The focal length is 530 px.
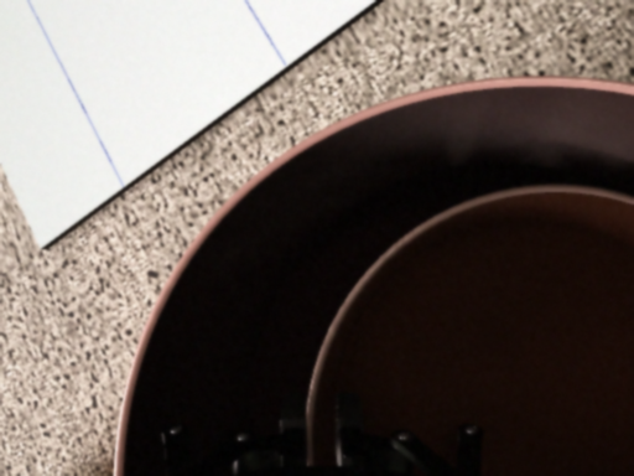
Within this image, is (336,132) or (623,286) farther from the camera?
(623,286)

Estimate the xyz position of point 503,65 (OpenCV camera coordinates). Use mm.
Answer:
(78, -72, 220)

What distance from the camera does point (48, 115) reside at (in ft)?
0.91

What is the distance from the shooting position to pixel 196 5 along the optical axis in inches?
10.13

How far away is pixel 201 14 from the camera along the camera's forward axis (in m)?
0.26

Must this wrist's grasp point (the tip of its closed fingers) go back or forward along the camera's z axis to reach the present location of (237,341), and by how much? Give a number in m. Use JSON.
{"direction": "forward", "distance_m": 0.038}

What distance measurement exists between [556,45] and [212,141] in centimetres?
15.8

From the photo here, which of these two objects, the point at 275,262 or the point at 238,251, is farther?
the point at 275,262

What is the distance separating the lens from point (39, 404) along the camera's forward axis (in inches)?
10.69

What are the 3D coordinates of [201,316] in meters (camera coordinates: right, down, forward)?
(-0.039, 0.027, 0.177)

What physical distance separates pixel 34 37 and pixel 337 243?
203mm

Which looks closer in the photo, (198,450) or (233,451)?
(233,451)

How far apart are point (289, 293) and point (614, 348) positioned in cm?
12.8

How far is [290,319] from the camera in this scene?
233mm

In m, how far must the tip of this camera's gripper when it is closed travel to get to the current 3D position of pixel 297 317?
0.06

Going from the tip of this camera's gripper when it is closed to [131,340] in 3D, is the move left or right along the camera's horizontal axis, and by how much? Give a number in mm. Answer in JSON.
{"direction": "left", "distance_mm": 93}

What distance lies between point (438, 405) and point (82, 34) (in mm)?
251

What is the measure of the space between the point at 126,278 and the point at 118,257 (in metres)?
0.01

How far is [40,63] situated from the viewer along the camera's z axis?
28.1 cm

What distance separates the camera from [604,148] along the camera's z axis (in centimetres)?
16.5

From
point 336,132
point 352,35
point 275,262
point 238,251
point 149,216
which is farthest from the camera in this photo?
point 149,216

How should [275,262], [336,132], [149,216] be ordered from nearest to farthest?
[336,132]
[275,262]
[149,216]

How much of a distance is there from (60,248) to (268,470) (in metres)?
0.20

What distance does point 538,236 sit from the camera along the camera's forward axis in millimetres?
182

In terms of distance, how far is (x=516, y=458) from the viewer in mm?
181

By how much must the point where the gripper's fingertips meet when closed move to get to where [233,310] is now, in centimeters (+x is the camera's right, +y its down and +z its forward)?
(-3.4, -3.3, 2.3)

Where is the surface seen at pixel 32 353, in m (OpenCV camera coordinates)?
(-0.149, 0.061, 0.275)
